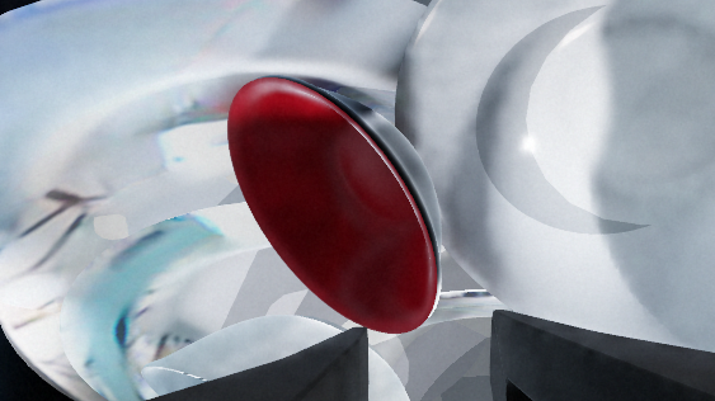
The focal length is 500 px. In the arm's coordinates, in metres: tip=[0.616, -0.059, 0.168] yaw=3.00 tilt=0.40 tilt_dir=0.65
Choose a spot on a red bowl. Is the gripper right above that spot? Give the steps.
Red bowl: at (318, 155)
Where the gripper would land: (497, 145)
Offset right in the picture ≈ -0.066 m
Offset up in the picture ≈ -0.006 m
Picture right, in the arm's axes = (cos(yaw), sin(yaw)) = (cos(3.00), sin(3.00)) = (-0.990, 0.141)
Picture up, in the arm's axes = (-sin(yaw), cos(yaw)) = (-0.141, -0.990)
Move = offset right · picture right + offset up · picture up = -0.066 · (-0.990, 0.141) + (-0.006) · (-0.141, -0.990) = (0.066, -0.003) m
New position = tip + move = (0.616, -0.059) + (0.066, -0.003) = (0.682, -0.062) m
Distance to move = √(0.066² + (-0.003)²) = 0.066 m
Lined up (within 0.02 m)? 0.066 ≥ 0.02, so no
